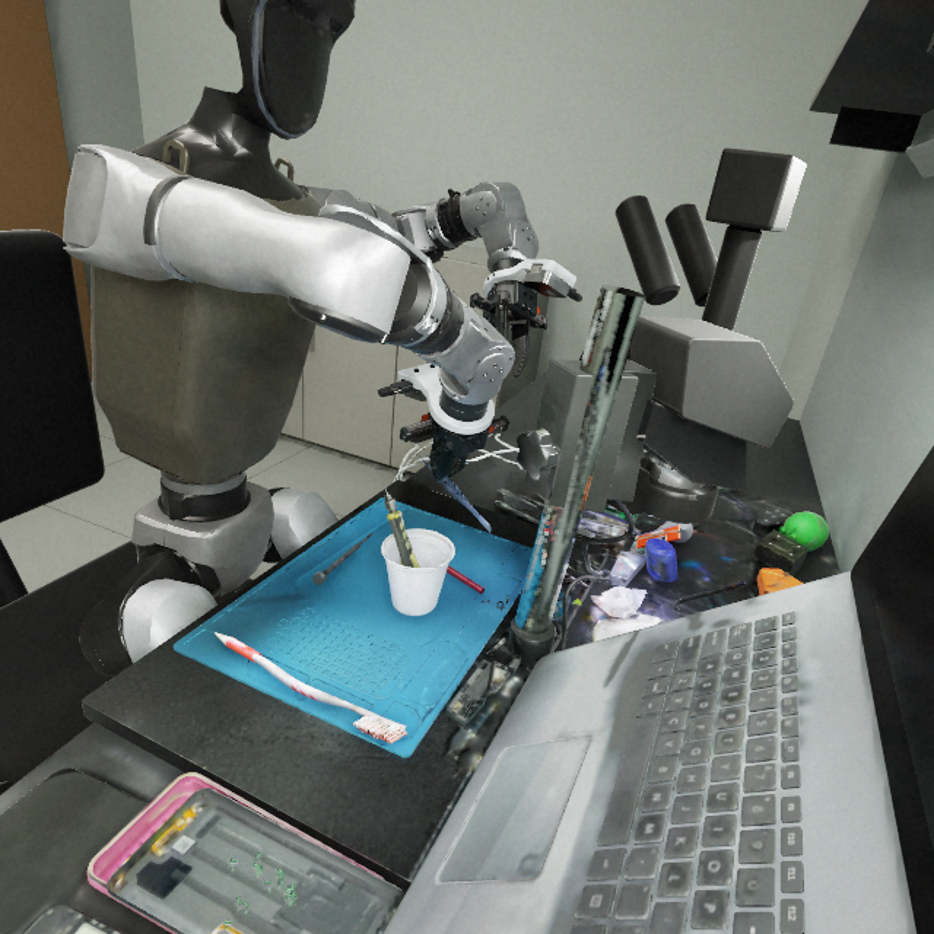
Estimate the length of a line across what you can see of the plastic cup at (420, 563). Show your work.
True size ≈ 8.3 cm
Edges: (413, 528), (431, 611)
Size in pixels = √((431 - 413)² + (611 - 528)²) = 85 px
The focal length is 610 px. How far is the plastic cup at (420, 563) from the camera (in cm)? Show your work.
Distance = focal length · true size / size in pixels = 610 · 8.3 / 85 = 59.6 cm
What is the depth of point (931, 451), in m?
0.372
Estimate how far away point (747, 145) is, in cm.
199.6
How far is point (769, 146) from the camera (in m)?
1.978
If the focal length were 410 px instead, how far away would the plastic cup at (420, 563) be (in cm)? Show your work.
Distance = focal length · true size / size in pixels = 410 · 8.3 / 85 = 40.0 cm
